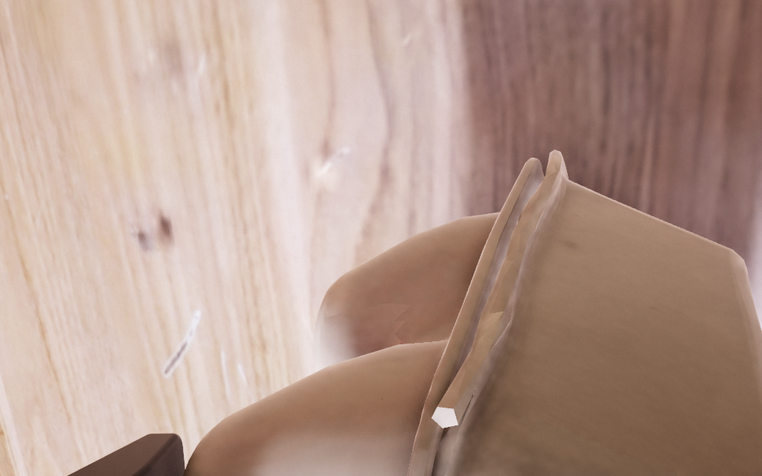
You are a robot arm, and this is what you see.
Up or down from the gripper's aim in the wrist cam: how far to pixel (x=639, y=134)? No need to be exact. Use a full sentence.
In end-effector coordinates, the vertical delta from the gripper's pointing axis to pixel (x=639, y=134) is 3 cm up.
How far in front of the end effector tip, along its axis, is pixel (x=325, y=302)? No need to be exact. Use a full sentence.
Along the tool axis, pixel (x=325, y=302) sits beyond the tool tip by 4 cm.
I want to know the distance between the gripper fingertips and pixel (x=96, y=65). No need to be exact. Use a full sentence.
The gap between the jaw tips and pixel (x=96, y=65) is about 22 cm.
